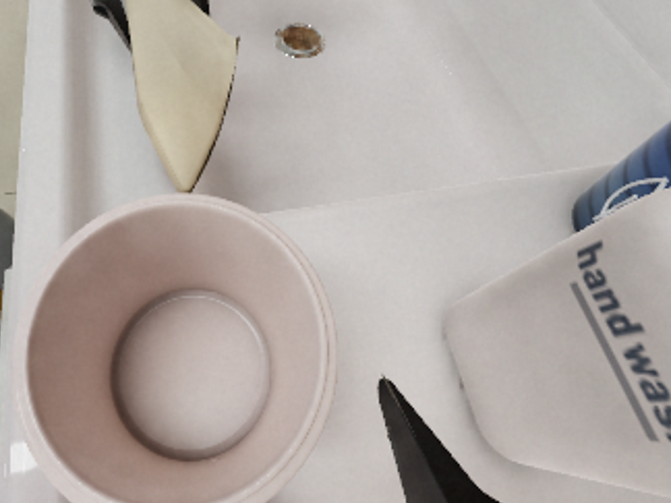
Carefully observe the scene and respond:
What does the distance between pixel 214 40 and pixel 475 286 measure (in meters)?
0.184

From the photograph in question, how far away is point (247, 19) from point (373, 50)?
0.511 ft

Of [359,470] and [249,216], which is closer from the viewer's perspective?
[249,216]

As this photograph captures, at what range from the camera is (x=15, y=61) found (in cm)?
101.1

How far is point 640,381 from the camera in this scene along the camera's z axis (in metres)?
0.135

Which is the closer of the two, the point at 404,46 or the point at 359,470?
the point at 359,470

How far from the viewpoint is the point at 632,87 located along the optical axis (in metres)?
0.348

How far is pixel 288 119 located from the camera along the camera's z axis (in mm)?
421

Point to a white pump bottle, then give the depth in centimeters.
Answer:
(655, 323), 12.9 centimeters

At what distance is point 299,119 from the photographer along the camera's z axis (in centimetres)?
42.5

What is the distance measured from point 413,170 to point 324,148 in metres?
0.088

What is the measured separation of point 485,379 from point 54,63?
0.868 ft

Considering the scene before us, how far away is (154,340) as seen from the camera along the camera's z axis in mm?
173

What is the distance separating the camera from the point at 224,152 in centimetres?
37.6

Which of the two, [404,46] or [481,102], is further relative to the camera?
[404,46]

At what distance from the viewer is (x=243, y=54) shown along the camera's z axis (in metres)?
0.435

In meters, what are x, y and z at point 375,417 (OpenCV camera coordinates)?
(0.011, 0.069, 0.199)

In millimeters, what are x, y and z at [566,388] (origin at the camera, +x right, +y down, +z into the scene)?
(64, 39, 158)

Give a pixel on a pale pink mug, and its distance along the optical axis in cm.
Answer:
[183, 303], 18.2 cm
